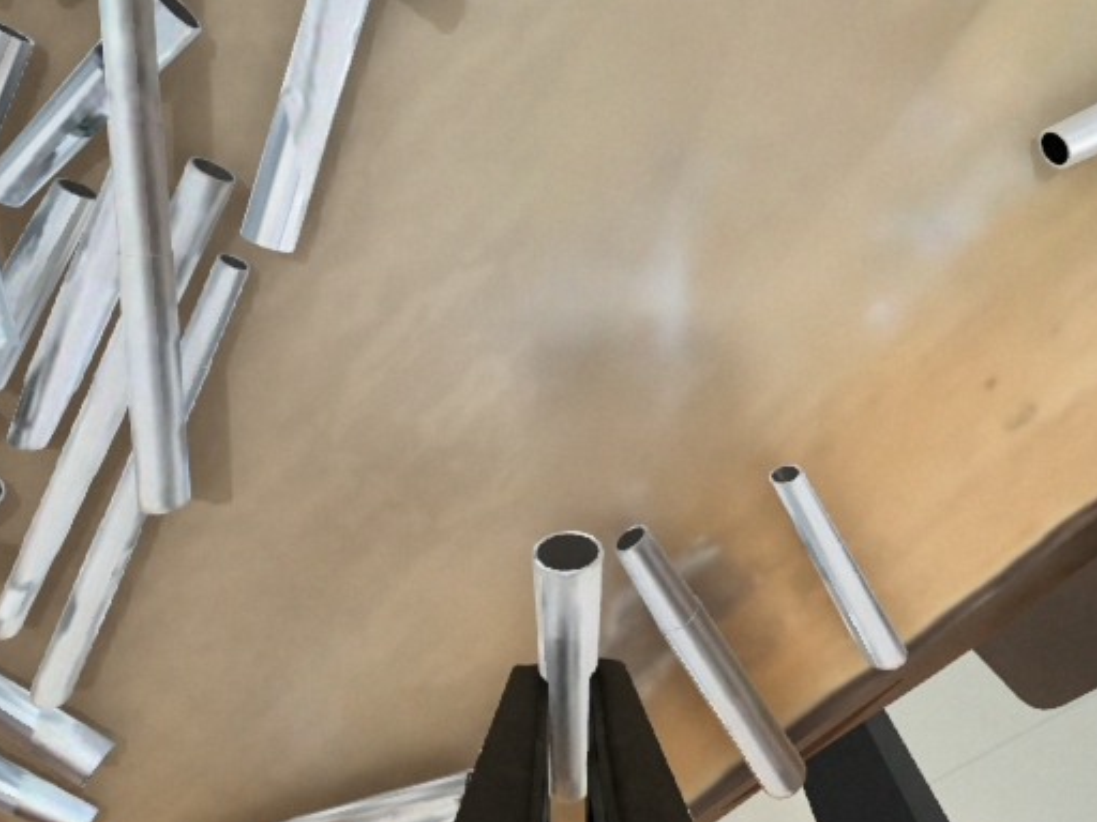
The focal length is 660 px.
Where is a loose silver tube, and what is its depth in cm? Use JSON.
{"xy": [648, 568], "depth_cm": 11.2}
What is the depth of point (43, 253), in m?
0.102
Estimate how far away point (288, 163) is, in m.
0.095
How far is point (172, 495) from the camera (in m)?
0.103
